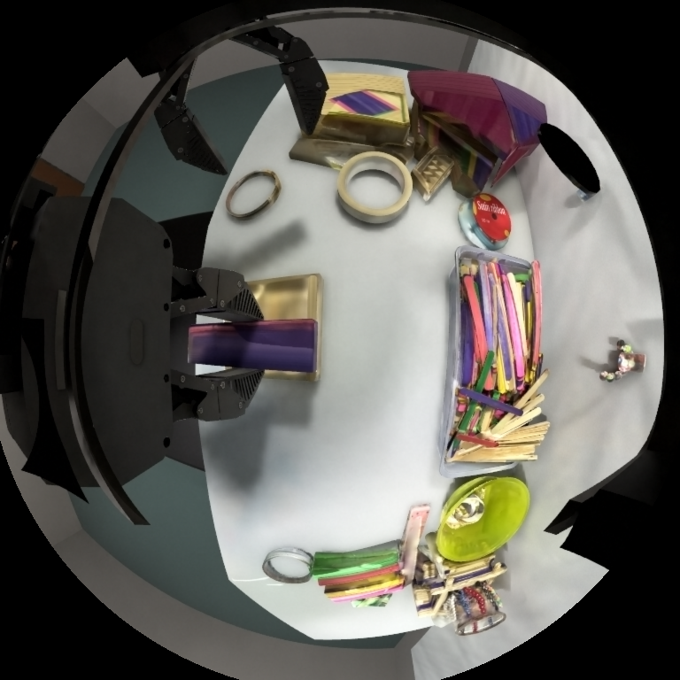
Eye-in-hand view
What's the move from fingertips to the green plastic bowl at (497,517), per gripper axis? Use a full sentence.
In the tool frame, the green plastic bowl at (497,517) is offset from the fingertips by 29.7 centimeters to the right, 24.5 centimeters down and 5.0 centimeters forward.

